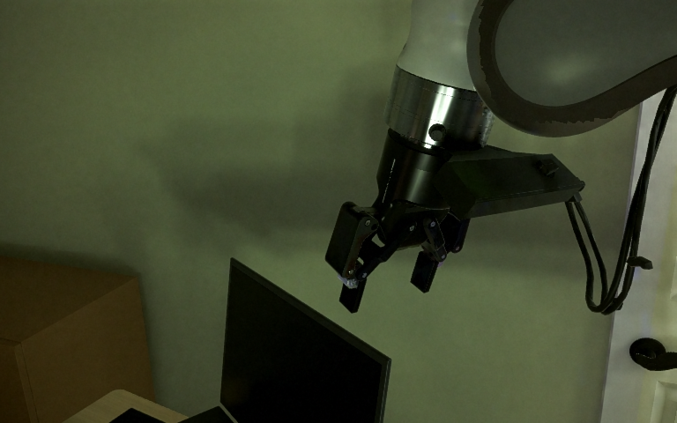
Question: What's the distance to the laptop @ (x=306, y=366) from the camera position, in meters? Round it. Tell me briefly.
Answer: 0.6 m.

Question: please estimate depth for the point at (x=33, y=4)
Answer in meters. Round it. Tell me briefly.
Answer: 1.6 m or so.

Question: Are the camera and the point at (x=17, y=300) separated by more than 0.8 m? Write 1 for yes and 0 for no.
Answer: 1

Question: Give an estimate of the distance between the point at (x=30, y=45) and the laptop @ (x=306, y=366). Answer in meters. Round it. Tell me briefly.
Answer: Approximately 1.6 m.

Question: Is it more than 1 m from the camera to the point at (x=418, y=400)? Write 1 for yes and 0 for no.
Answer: 1

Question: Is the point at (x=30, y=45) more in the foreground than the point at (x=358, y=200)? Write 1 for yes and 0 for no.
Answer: 0

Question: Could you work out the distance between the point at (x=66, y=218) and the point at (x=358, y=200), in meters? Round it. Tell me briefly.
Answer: I'd say 1.1 m.

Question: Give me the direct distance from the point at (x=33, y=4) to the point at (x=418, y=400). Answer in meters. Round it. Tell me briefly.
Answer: My estimate is 1.6 m.

